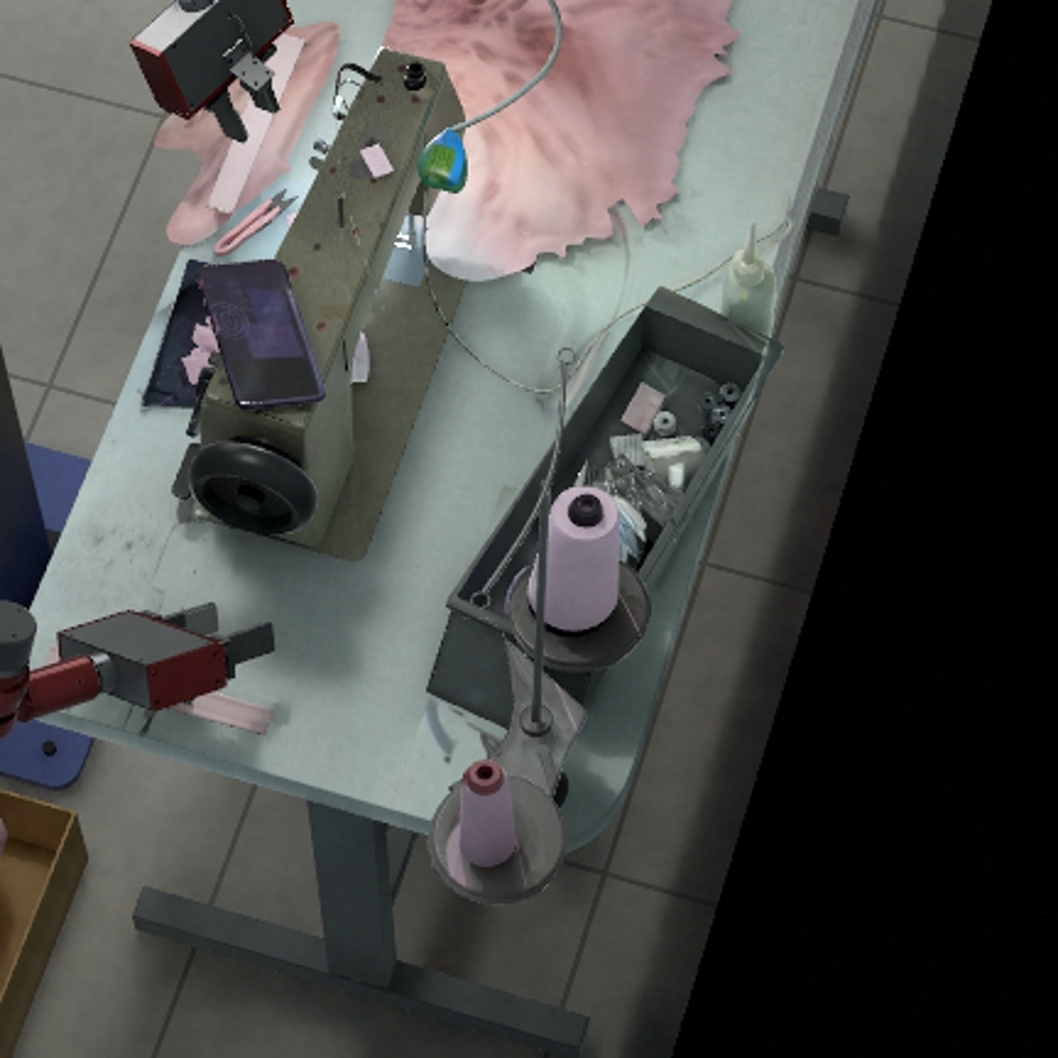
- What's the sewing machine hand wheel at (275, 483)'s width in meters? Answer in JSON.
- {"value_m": 0.12}
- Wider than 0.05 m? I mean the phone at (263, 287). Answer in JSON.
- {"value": true}
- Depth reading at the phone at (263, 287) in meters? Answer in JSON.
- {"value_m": 3.31}
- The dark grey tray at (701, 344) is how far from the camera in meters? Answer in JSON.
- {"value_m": 3.53}
